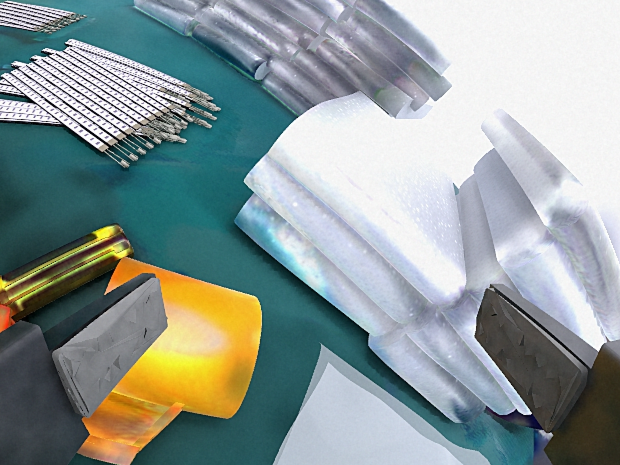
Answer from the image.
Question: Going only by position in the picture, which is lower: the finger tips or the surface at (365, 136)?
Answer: The finger tips

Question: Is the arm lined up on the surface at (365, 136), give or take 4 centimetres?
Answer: No

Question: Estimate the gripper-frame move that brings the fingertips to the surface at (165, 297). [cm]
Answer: left: 7.9, then down: 2.5, then forward: 5.7

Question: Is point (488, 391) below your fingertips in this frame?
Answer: Yes

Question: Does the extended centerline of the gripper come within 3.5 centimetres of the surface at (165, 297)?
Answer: No

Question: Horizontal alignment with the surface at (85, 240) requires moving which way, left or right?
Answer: left

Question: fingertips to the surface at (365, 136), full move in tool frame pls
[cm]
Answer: right: 4.3, then up: 7.3, then forward: 23.7

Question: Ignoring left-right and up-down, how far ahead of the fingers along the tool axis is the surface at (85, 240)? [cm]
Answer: 9.9

